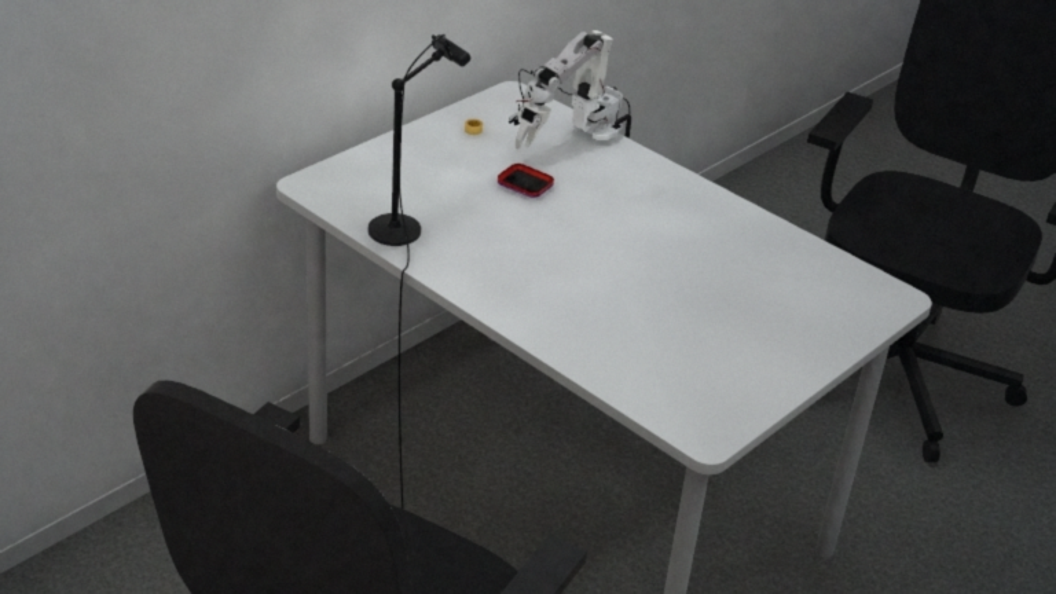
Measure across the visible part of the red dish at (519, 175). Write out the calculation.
Actual size ≈ 10.6 cm
Opposite edges: (504, 170), (547, 187)
Size in the image = √((547 − 504)² + (187 − 170)²) = 46 px
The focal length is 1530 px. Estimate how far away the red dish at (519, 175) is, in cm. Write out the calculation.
Depth = focal length × actual size / size in the image = 1530 × 10.6 / 46 = 352.6 cm
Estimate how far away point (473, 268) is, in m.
3.053
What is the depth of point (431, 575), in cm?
270.4
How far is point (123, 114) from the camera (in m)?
2.940
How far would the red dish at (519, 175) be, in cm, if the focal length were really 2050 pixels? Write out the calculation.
Depth = focal length × actual size / size in the image = 2050 × 10.6 / 46 = 472.4 cm
